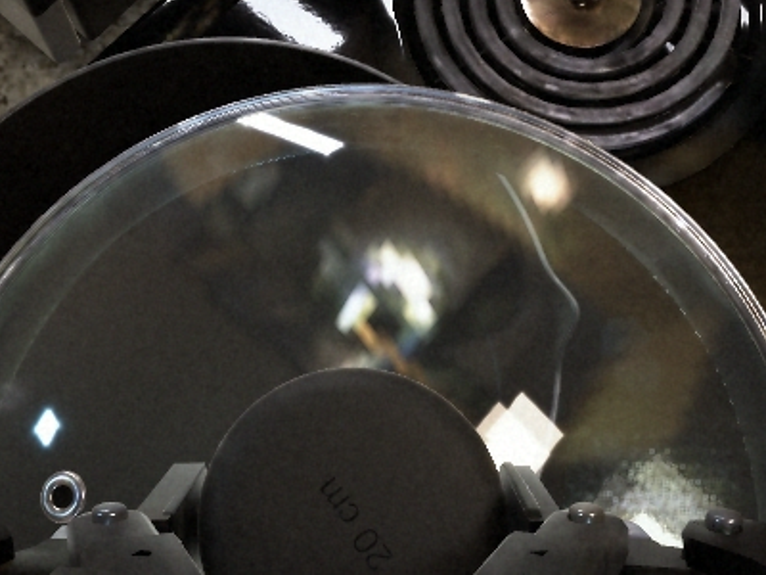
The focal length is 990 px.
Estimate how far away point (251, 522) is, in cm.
16.8
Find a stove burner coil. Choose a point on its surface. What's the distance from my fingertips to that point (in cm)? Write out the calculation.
Where the fingertips would meet: at (355, 510), depth ≈ 19.2 cm
Stove burner coil: at (594, 31), depth ≈ 43.1 cm
Forward = object depth − fingertip depth = 43.1 − 19.2 = 23.9 cm
Right of the fingertips ≈ 9.8 cm
Down from the fingertips ≈ -14.9 cm
Straight-line distance = √(forward² + right² + down²) = √(23.9² + 9.8² + (-14.9)²) = 29.8 cm
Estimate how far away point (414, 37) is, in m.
0.450
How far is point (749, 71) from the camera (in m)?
0.432
